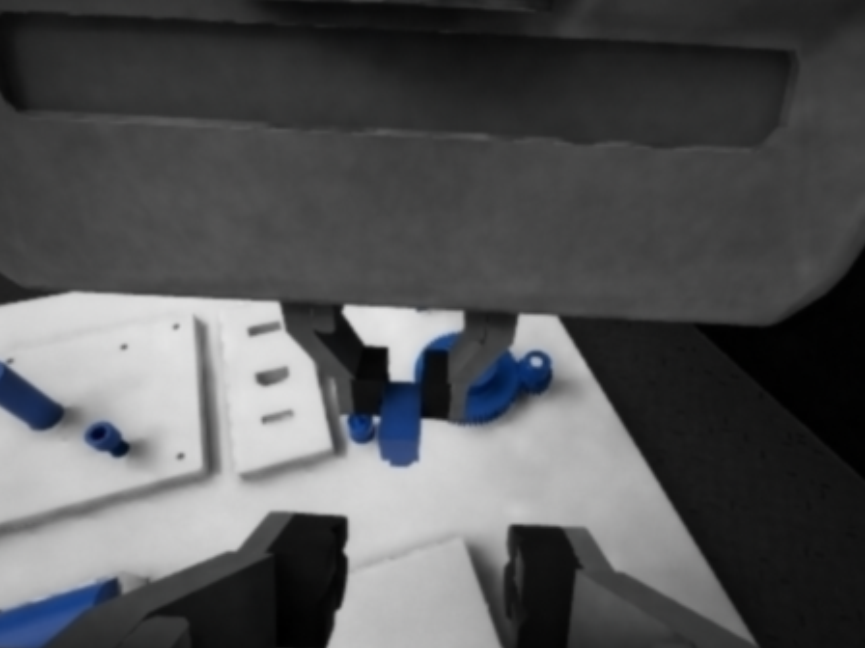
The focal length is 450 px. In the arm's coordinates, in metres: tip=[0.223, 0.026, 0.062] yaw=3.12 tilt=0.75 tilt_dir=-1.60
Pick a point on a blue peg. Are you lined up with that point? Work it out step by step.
Blue peg: pixel (35, 402)
Where the gripper would land, going straight down: (423, 614)
Gap right in the image ≈ -0.200 m
Gap up in the image ≈ 0.084 m
Image right, in the arm's axes = (cos(yaw), sin(yaw)) = (cos(3.12), sin(3.12)) = (-1.000, 0.022)
Image up, in the arm's axes = (-sin(yaw), cos(yaw)) = (-0.022, -1.000)
Move = gap right · image right + gap up · image up = -0.200 · (-1.000, 0.022) + 0.084 · (-0.022, -1.000) = (0.198, -0.088) m
Goal = tip + move = (0.223, 0.026) + (0.198, -0.088) = (0.421, -0.062) m
Length of the move = √(0.198² + (-0.088)²) = 0.217 m
Lined up (within 0.02 m)? 0.217 ≥ 0.02, so no
